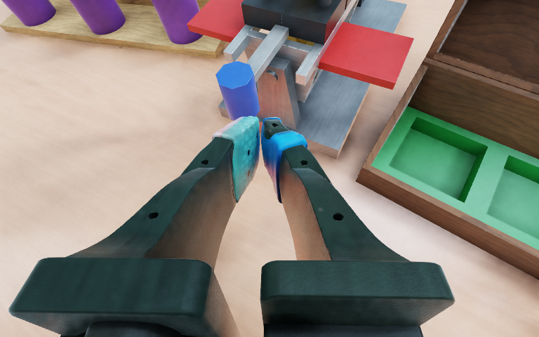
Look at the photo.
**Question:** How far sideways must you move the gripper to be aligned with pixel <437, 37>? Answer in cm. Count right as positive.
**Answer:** 9.2

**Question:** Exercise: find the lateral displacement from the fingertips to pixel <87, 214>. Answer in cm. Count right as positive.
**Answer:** -12.2

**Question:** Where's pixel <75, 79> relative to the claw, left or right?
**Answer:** left

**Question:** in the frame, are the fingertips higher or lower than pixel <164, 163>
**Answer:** higher

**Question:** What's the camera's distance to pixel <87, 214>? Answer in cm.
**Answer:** 18.6

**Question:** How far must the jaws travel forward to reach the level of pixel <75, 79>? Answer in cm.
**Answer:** 13.8

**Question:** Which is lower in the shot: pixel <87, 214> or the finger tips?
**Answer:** pixel <87, 214>

